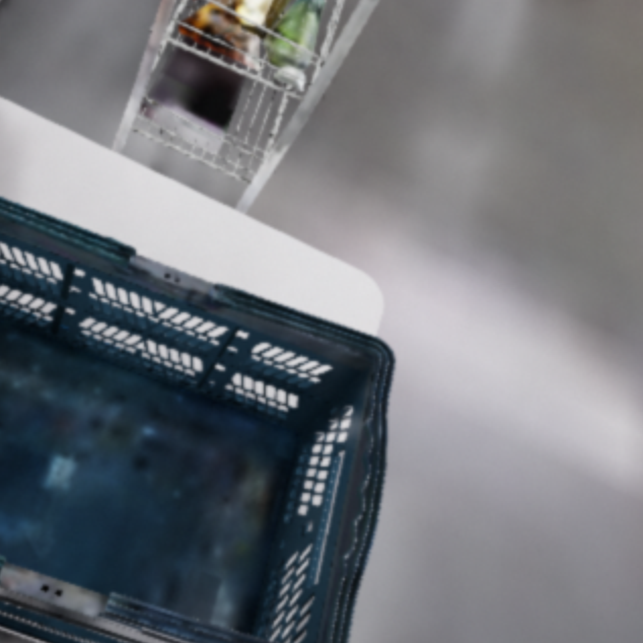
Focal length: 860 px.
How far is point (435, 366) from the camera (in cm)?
163.4
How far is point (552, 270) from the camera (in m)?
1.85
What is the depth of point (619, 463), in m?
1.65
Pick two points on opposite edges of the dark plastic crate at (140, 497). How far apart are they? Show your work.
Physical size ≈ 24.9 cm
Edges: (25, 636), (164, 264)
Apparent size = √((164 − 25)² + (636 − 264)²) = 397 px
